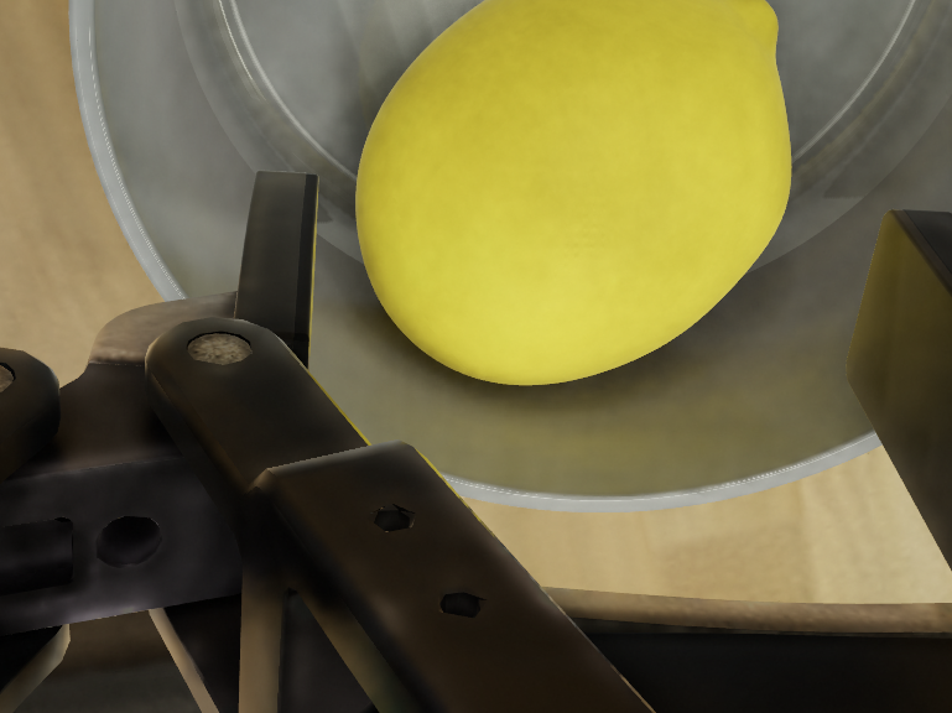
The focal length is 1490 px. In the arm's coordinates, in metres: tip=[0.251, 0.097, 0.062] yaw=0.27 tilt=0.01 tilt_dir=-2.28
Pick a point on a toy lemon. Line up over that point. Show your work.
Toy lemon: pixel (474, 198)
Spot straight below the gripper: (573, 214)
Offset right in the picture ≈ -0.012 m
Offset up in the picture ≈ -0.001 m
Picture right, in the arm's axes = (cos(yaw), sin(yaw)) = (cos(0.27), sin(0.27)) = (0.964, 0.267)
Picture up, in the arm's axes = (-sin(yaw), cos(yaw)) = (-0.267, 0.964)
Move = offset right · picture right + offset up · picture up = -0.012 · (0.964, 0.267) + (-0.001) · (-0.267, 0.964) = (-0.011, -0.004) m
Goal = tip + move = (0.251, 0.097) + (-0.011, -0.004) = (0.240, 0.093) m
Length of the move = √((-0.011)² + (-0.004)²) = 0.012 m
Lined up to begin with (within 0.02 m)? 0.012 < 0.02, so yes
